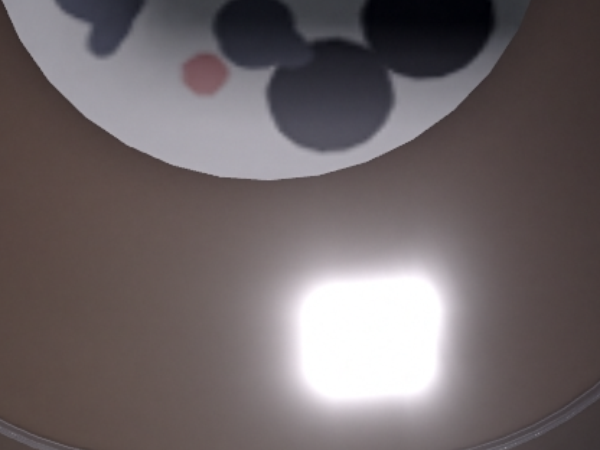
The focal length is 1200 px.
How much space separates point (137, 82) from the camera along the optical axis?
0.283ft

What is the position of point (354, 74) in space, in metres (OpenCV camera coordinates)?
(0.004, -0.011, 0.086)

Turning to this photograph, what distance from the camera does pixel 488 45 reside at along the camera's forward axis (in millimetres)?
86

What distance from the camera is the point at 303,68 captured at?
0.282 feet

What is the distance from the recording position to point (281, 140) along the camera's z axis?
0.292ft

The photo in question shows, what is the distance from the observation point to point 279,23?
0.277 ft

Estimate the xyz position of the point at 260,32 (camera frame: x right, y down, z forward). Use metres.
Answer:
(-0.003, -0.014, 0.085)

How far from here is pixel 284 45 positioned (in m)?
0.085

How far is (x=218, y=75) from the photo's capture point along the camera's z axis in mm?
86

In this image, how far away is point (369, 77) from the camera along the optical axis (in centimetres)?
8.7

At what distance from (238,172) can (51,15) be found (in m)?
0.018

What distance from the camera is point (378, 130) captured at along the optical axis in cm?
8.9

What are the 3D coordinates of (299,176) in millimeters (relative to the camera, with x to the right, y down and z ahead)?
(0, -4, 91)

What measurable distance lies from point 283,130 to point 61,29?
1.8 cm
